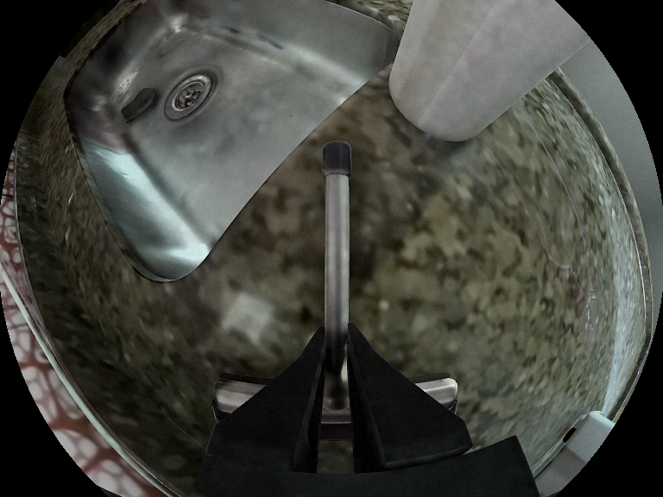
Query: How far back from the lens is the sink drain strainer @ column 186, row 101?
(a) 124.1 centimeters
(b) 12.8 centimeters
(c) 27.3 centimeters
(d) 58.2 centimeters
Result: c
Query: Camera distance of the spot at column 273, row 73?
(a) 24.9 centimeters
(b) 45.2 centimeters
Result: a
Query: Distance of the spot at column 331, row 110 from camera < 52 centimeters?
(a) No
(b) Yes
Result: b
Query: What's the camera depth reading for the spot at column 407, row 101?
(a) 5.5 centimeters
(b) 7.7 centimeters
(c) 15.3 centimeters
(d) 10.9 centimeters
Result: d
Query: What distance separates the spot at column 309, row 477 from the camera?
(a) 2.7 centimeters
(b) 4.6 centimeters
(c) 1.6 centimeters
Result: a
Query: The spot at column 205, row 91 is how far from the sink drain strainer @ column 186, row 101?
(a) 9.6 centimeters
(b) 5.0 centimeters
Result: b
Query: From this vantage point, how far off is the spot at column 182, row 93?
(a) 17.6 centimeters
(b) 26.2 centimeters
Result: b
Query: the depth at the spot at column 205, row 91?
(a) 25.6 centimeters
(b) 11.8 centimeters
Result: a
